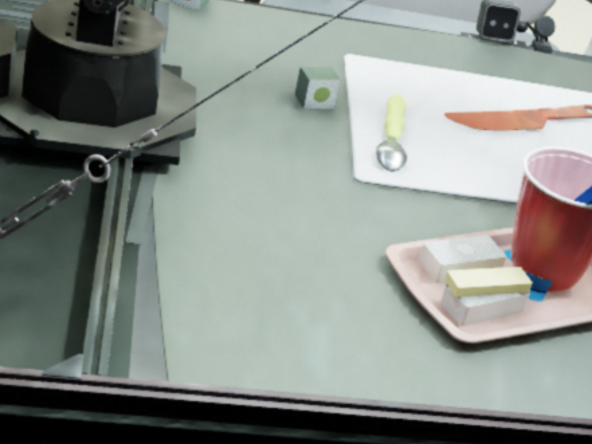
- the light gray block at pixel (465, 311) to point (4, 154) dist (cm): 45
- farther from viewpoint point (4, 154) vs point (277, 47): point (277, 47)
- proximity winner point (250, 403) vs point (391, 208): point (250, 403)
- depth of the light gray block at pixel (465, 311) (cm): 117
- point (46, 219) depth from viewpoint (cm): 121
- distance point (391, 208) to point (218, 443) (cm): 38
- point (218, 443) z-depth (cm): 103
